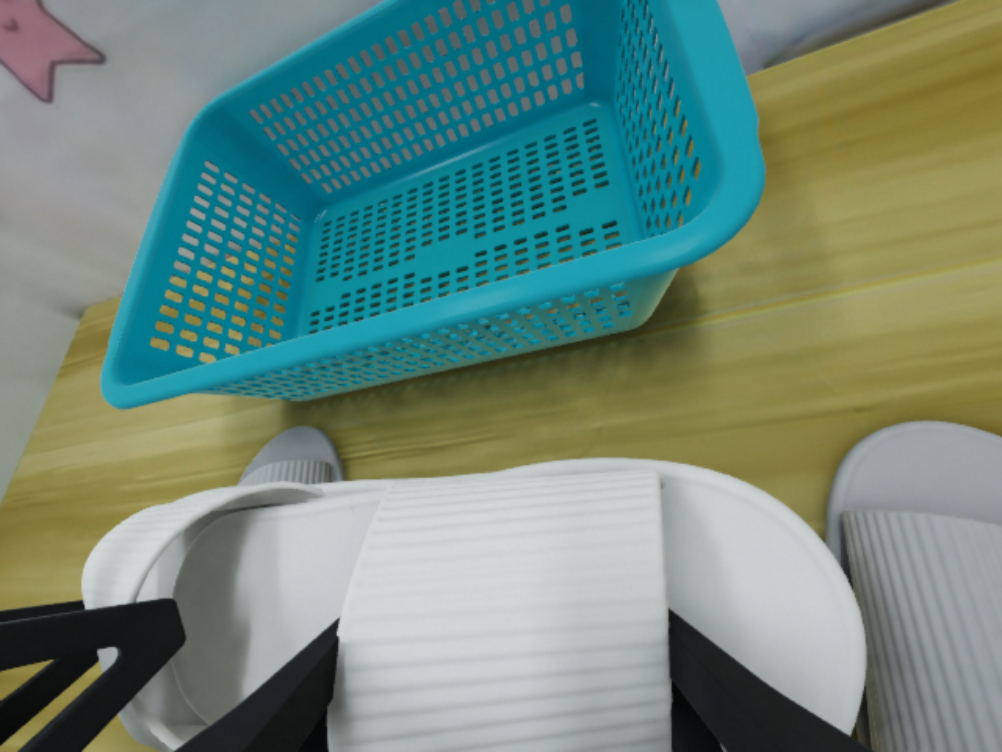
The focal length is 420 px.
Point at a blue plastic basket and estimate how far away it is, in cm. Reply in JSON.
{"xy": [232, 146], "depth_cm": 33.7}
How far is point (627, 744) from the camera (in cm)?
8.1
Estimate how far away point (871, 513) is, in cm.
16.0
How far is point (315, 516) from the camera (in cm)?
15.5
